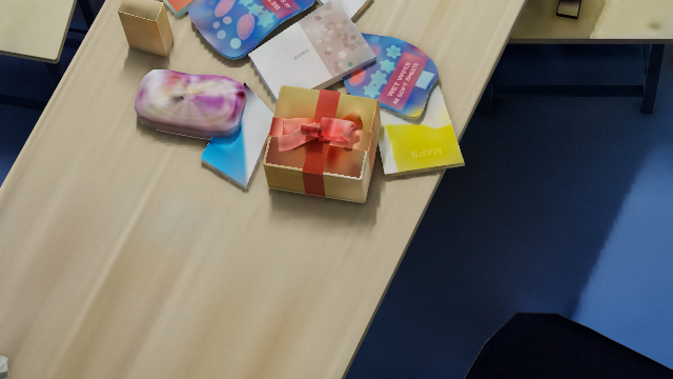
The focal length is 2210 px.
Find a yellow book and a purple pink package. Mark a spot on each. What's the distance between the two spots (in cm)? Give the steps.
Yellow book: pixel (425, 143), depth ≈ 443.4 cm
Purple pink package: pixel (196, 111), depth ≈ 444.3 cm
Offset in the image plane ≈ 46.6 cm
Depth offset = 444.3 − 443.4 = 0.9 cm
Total distance = √(offset in the image plane² + depth offset²) = √(46.6² + 0.9²) = 46.6 cm
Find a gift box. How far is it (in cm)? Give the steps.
Position in the image: (333, 125)
Edge pixels: (269, 133), (375, 153)
Size in the image = √((375 − 269)² + (153 − 133)²) = 108 px
True size ≈ 21.5 cm
Depth = focal length × true size / size in the image = 2210 × 21.5 / 108 = 440.0 cm
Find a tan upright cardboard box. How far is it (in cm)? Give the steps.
Position in the image: (144, 28)
Edge pixels: (123, 28), (170, 28)
Size in the image = 170 − 123 = 47 px
True size ≈ 9.6 cm
Depth = focal length × true size / size in the image = 2210 × 9.6 / 47 = 451.4 cm
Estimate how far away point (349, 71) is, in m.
4.498
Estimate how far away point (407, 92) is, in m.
4.470
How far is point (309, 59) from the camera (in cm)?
450.9
